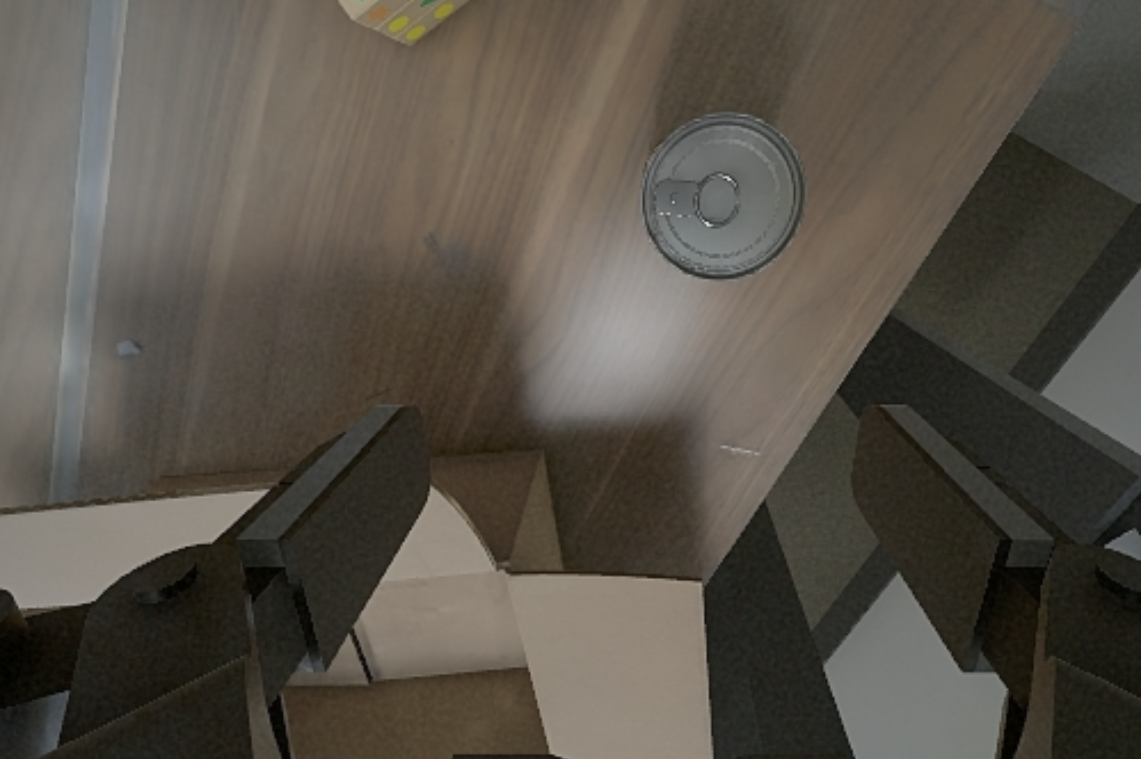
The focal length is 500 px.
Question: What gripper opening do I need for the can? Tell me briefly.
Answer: About 2.6 in.

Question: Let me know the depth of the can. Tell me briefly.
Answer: The depth is 7.9 in.

